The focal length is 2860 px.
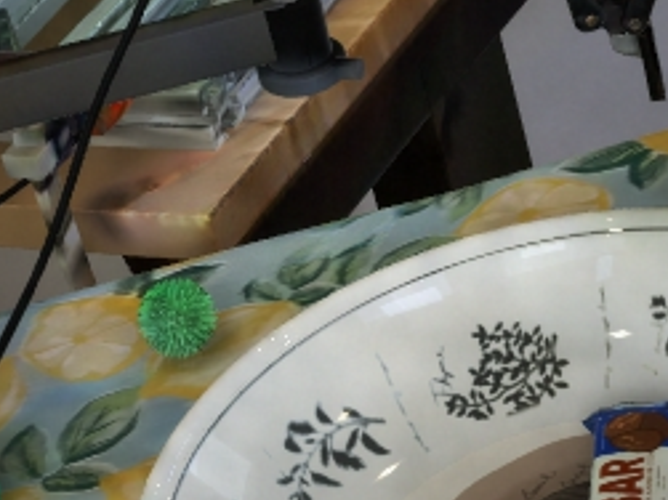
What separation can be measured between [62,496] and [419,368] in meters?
0.18

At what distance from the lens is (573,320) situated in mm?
1273

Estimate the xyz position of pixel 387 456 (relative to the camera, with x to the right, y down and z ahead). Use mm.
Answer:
(23, 90, 1248)

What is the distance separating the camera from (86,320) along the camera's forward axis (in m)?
1.44

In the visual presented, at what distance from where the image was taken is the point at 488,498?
122.1 centimetres

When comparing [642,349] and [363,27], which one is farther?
[363,27]

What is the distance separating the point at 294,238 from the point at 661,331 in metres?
0.26

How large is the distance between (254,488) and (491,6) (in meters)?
0.62

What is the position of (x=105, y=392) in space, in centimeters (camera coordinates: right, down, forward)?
(-11.0, 6.9, 137.8)

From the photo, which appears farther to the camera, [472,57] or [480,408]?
[472,57]

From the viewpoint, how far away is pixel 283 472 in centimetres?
123.0

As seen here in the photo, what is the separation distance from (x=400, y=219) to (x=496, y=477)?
24.1 centimetres

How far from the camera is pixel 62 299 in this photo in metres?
1.46

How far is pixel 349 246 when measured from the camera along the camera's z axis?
1434 millimetres

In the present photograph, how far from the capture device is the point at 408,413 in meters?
1.26

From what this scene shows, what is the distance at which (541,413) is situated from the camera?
1256 millimetres

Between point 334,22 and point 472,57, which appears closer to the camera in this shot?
point 334,22

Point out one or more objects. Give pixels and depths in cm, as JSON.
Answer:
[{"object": "wrapped snack bar", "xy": [642, 458], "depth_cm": 118.3}, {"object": "green spiky ball", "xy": [190, 315], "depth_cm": 136.5}]
